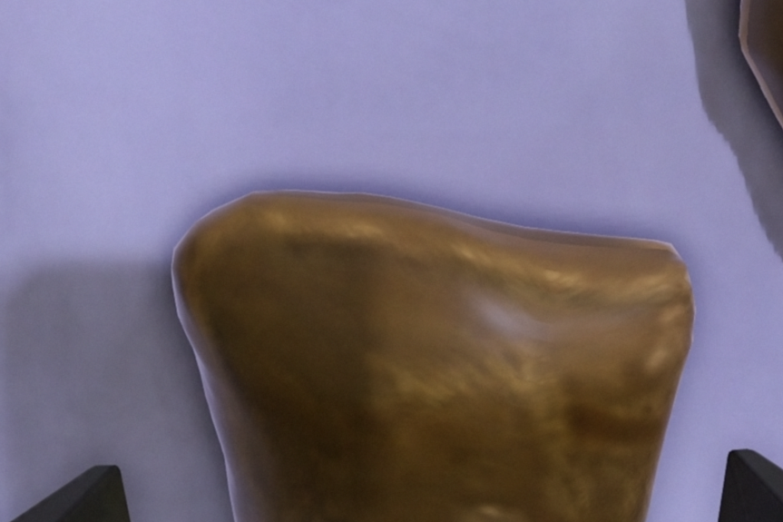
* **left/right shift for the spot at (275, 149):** 0.7 inches left
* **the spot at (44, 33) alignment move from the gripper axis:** 1.8 inches left, 2.1 inches up
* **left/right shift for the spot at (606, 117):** 0.9 inches right
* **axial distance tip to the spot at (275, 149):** 0.8 inches
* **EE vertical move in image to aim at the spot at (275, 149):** Up
